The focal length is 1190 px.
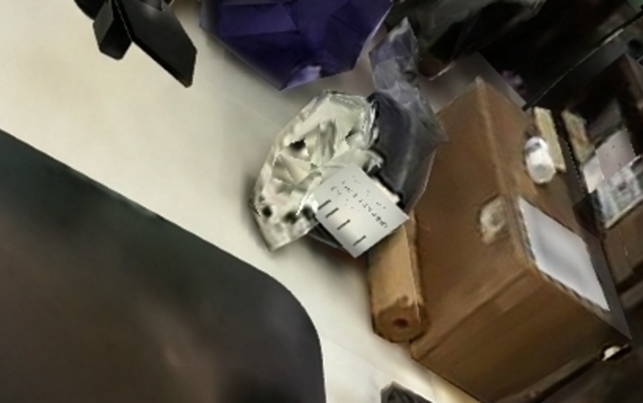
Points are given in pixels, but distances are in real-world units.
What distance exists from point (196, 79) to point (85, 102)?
27.5 cm

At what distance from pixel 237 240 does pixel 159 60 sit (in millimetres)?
1394

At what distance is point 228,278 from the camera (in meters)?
0.31

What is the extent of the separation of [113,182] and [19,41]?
9.40 inches

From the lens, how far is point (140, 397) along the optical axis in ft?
0.85

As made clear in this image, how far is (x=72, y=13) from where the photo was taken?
5.594ft

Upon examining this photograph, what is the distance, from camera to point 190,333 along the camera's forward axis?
0.28 meters

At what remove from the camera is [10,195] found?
10.58 inches

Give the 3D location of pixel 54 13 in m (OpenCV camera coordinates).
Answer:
(-0.382, -0.268, 1.672)

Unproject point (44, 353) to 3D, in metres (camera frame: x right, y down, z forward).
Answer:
(-0.057, 0.031, 0.247)

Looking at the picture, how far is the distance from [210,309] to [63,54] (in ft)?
4.57

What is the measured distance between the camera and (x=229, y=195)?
5.575ft

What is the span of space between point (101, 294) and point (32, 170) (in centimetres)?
3.5

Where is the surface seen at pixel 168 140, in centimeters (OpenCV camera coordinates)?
(-21.7, -8.6, 167.7)

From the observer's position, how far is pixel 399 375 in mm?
1718

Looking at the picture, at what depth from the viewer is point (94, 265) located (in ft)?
0.90

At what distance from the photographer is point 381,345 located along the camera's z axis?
1734 millimetres
